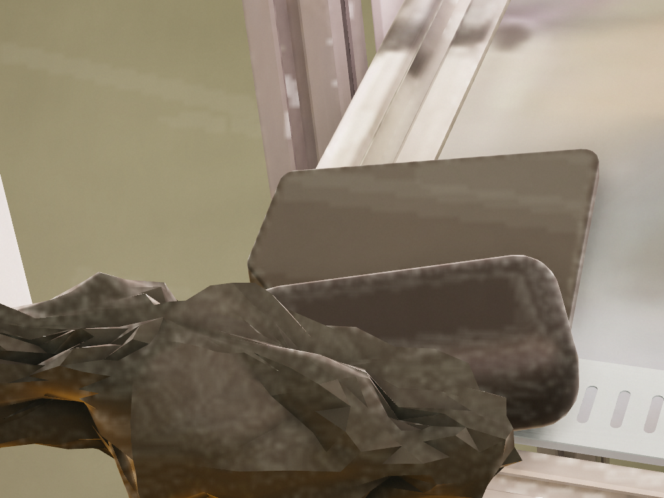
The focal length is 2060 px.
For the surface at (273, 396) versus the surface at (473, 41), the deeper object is the surface at (473, 41).
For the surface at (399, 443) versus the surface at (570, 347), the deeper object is the surface at (570, 347).
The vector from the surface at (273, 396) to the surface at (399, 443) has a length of 2.7 centimetres.
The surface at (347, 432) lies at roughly 40.0 centimetres from the camera.
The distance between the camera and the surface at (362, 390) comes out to 40.7 centimetres.
